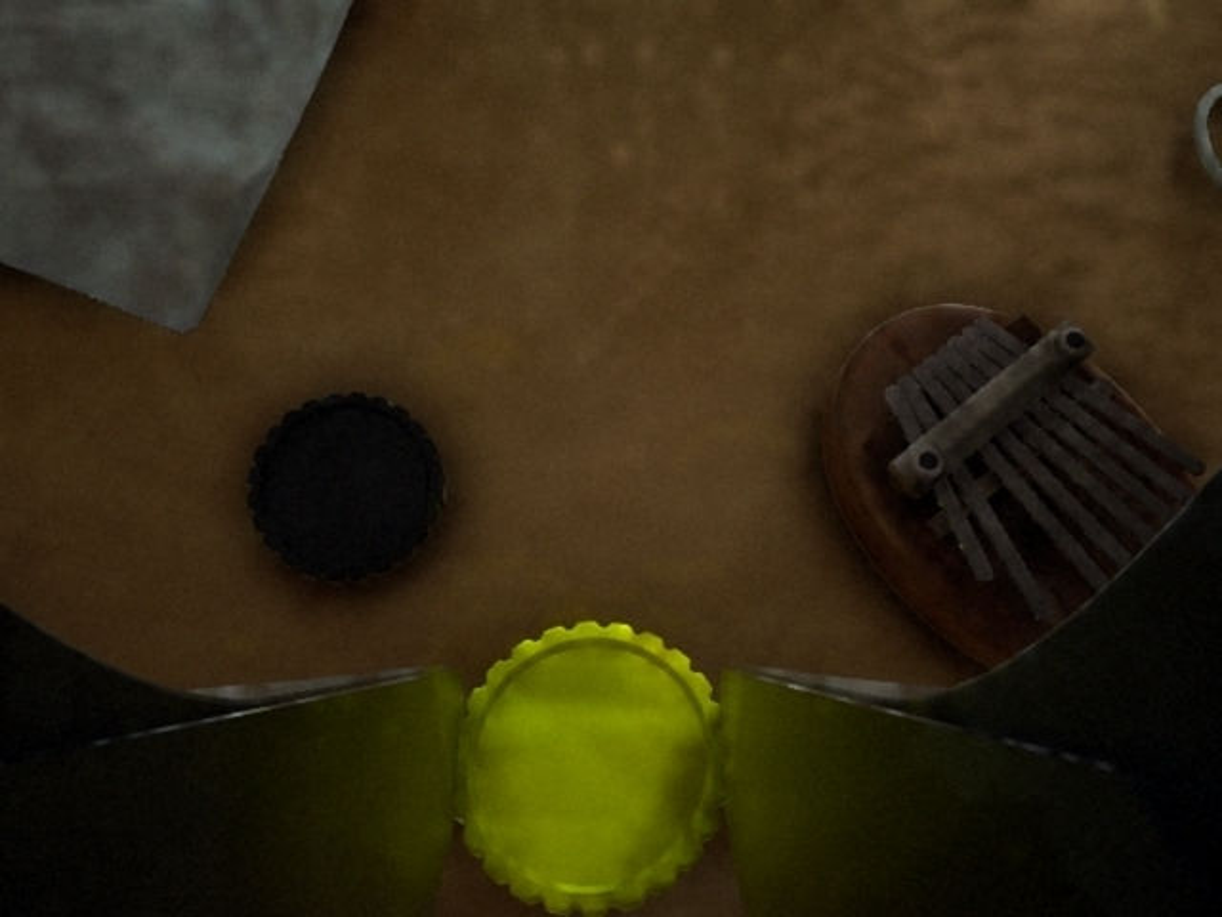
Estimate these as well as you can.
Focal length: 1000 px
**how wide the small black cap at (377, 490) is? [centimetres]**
~3.2 cm

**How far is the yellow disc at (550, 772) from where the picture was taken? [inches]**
~4.6 in

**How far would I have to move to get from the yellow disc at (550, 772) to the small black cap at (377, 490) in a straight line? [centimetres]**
~6.8 cm

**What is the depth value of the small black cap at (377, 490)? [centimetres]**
~16.8 cm

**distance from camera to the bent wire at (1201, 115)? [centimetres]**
~19.9 cm

